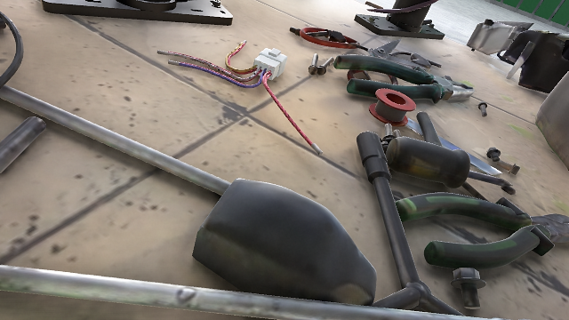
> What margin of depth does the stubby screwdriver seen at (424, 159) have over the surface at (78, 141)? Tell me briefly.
That's about 0.05 metres.
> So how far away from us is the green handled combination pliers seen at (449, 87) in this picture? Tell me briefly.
0.42 metres, roughly.
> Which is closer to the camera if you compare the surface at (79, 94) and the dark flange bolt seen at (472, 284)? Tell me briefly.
It's the dark flange bolt seen at (472, 284).
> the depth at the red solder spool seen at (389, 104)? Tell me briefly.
About 0.32 metres from the camera.
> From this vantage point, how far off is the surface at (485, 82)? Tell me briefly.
The camera is 0.53 metres from the surface at (485, 82).
